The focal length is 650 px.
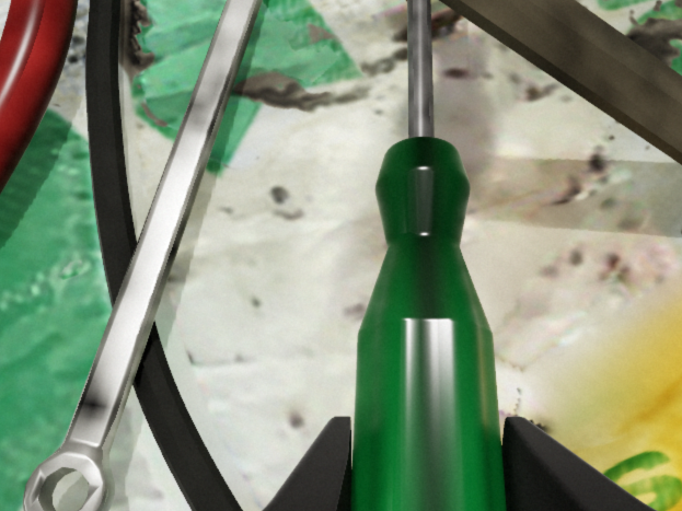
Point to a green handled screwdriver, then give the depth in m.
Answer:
(402, 437), 0.096 m

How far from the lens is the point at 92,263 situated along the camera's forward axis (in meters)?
0.185

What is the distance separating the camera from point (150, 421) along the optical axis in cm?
16.2

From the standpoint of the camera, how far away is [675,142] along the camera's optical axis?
0.158 m

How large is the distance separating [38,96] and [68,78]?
0.082 feet

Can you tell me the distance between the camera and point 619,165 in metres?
0.190

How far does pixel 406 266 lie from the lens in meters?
0.109

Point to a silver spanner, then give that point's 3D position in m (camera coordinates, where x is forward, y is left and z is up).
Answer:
(153, 244), at (0.172, 0.048, 0.003)

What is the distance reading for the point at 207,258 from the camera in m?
0.185

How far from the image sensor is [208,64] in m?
0.194

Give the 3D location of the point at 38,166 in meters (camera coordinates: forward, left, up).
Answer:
(0.196, 0.089, 0.026)

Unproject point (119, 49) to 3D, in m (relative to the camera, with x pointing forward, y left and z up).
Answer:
(0.209, 0.070, 0.065)

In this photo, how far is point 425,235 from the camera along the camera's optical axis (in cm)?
11.2

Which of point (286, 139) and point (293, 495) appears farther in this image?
point (286, 139)

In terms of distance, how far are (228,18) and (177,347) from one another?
3.97 inches

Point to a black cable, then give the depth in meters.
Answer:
[110, 217], 0.179 meters

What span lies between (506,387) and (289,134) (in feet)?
0.315

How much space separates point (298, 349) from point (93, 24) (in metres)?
0.118

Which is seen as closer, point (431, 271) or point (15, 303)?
point (431, 271)

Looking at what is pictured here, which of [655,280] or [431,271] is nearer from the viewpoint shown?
[431,271]
